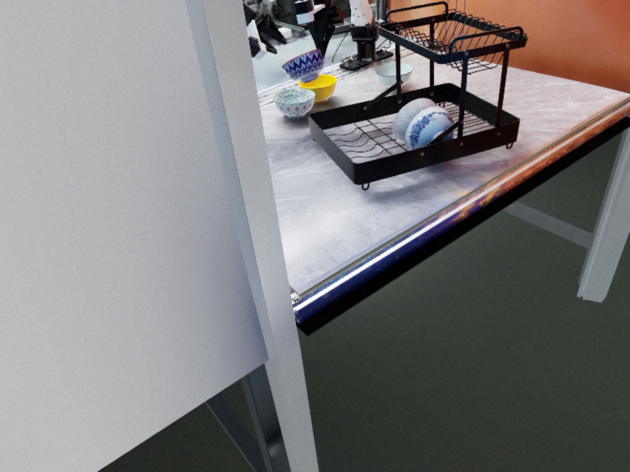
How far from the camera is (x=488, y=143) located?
1.088 metres

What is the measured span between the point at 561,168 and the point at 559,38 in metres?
0.529

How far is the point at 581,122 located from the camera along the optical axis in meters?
1.211

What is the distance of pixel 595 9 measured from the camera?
1.362 m

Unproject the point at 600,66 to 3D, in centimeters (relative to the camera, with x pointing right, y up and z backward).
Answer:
(82.0, 48.6, -141.9)

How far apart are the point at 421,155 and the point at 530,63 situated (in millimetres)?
812

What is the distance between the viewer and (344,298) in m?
0.901

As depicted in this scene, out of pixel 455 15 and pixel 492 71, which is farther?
pixel 492 71

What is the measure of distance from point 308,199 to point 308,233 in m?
0.120

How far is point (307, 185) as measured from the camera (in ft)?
3.557

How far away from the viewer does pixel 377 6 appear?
6.364ft

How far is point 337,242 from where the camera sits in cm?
91.7

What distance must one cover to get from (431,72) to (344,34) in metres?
0.899

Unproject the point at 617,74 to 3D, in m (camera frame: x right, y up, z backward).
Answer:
(0.851, 0.456, -1.393)

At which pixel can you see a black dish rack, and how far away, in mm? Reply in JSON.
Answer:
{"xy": [486, 113], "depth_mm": 1198}

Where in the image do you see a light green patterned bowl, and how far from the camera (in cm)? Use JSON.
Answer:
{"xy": [299, 103], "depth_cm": 131.9}

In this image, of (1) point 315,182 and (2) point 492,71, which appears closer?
(1) point 315,182

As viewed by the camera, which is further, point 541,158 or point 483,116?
point 483,116

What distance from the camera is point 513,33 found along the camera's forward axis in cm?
102.6
